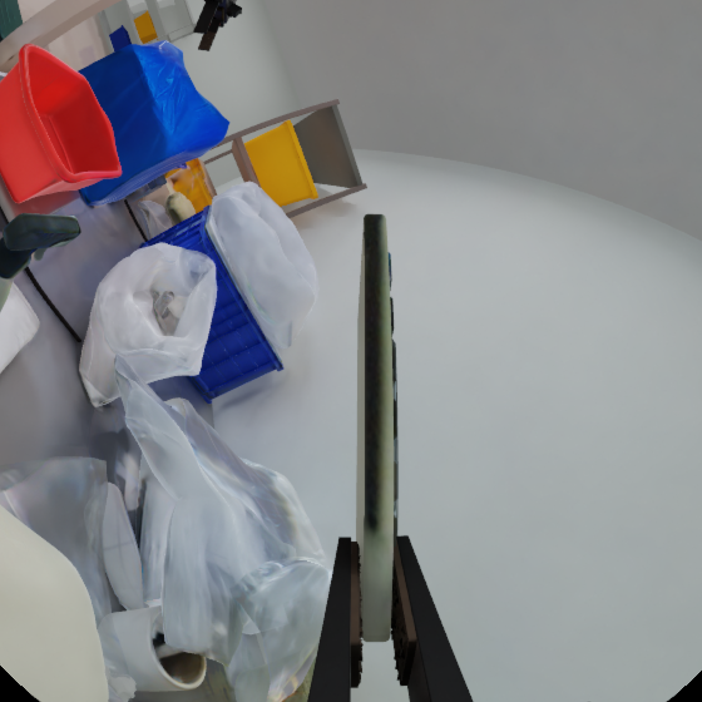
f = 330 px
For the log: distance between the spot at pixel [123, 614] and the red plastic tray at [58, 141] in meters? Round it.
0.72

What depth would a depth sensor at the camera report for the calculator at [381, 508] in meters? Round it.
0.09

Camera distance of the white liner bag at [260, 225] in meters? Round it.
0.72

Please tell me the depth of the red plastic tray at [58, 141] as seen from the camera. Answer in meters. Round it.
0.34

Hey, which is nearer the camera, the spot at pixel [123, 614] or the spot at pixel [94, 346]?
spot at pixel [123, 614]

